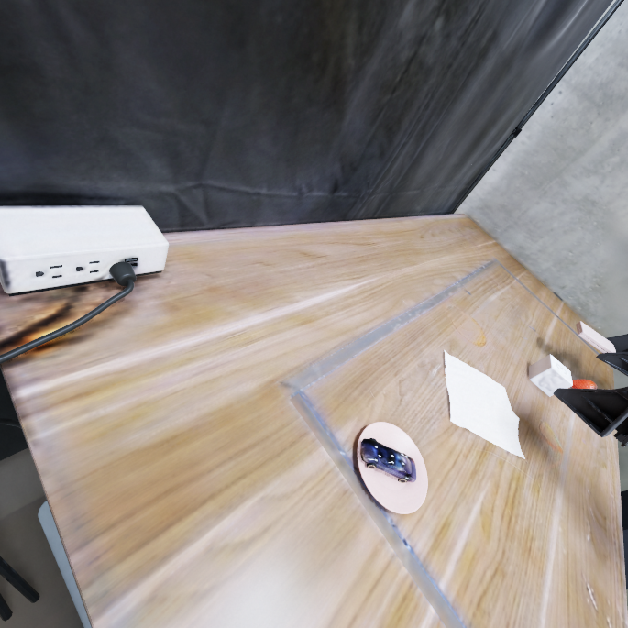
1. 20 cm — is the pink disc at (385, 434) closer than that to the camera?
No.
2. Would the white box at (20, 250) be farther from the viewpoint than the white cloth at (499, 427)?
No.
3. depth from camera for the white block at (556, 372)
Approx. 61.8 cm.
4. The surface at (611, 175) closer than the surface at (7, 50)?
No.
